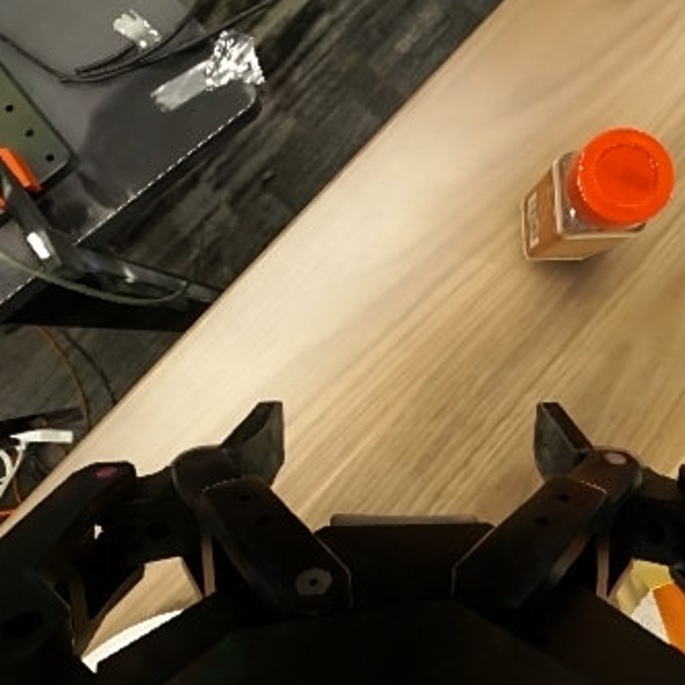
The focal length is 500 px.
Q: Point [384, 265] or point [172, 19], which one's closer? Answer in JSON.
A: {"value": "point [384, 265]"}
Q: Where along the depth axis is point [11, 399], counting from the camera? Measure in mm. Answer in JSON.
A: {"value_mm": 1514}
Q: I need to know if point [281, 380] is closer than 100 millimetres to the camera. Answer in JSON.
A: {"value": false}
Q: From the camera, how far is point [161, 644]? Measure in mm. Answer in JSON.
A: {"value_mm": 80}
